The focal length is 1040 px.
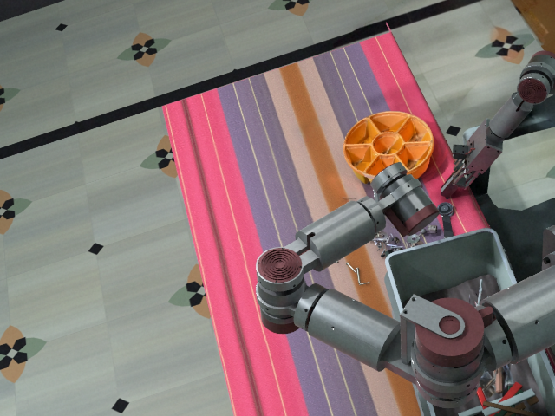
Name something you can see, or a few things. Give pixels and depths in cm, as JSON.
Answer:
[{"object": "dark grey wristwatch", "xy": [447, 230], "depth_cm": 227.5}]

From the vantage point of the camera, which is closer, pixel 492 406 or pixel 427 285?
pixel 492 406

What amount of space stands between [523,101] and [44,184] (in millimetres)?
2001

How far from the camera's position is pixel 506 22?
3.65 metres

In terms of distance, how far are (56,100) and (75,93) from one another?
76 mm

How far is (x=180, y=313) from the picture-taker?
3.12m

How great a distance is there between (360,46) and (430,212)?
1.15 m

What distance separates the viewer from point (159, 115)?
372.2 centimetres

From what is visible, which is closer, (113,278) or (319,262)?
(319,262)

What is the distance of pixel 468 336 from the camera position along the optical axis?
4.653 ft

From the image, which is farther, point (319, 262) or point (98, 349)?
point (98, 349)

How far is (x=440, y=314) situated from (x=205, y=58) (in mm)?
2581

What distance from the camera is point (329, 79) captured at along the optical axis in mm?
2686

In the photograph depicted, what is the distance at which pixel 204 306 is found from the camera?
3.12 meters

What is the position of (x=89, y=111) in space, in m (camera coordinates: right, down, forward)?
(-0.687, -0.354, 3.819)

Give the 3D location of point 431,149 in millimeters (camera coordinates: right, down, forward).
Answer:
(350, -133, 2375)

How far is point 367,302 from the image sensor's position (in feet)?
7.25

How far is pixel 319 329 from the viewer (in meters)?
1.59
